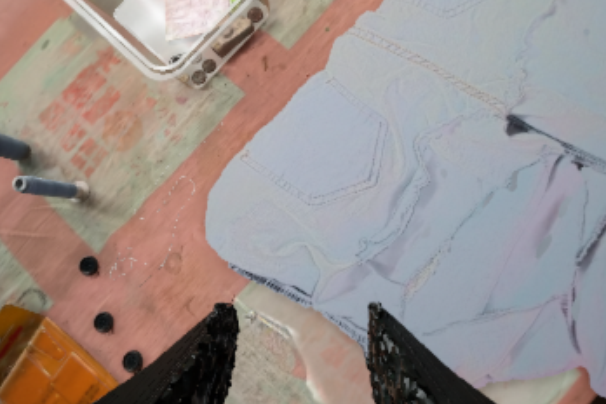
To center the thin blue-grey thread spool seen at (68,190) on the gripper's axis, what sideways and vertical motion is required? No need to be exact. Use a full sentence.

To line the gripper up with the thin blue-grey thread spool seen at (68,190) in its own frame, it should move 0.24 m to the left and 0.05 m down.

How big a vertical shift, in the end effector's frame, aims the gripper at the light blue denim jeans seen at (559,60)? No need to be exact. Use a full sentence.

Aligning the fingers with the light blue denim jeans, as seen in the wrist camera, takes a vertical move of 0.08 m up.

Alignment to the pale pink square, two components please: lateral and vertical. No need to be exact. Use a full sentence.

To aim the arm at the pale pink square, jog it 0.14 m to the left and 0.13 m up.

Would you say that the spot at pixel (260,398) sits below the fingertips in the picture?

Yes.

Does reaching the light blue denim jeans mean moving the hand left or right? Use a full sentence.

In this image, the light blue denim jeans sit on the gripper's right.

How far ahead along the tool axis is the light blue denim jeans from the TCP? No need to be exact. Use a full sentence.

In the pointing direction, the distance still to close between the jaws and the light blue denim jeans is 0.25 m.

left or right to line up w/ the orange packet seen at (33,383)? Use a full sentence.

To reach the orange packet seen at (33,383), the hand has to go left.

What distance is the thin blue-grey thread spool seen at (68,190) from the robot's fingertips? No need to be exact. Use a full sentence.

The separation between the fingertips and the thin blue-grey thread spool seen at (68,190) measures 0.32 m.

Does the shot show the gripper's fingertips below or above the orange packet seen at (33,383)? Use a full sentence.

In the shot, the gripper's fingertips are above the orange packet seen at (33,383).

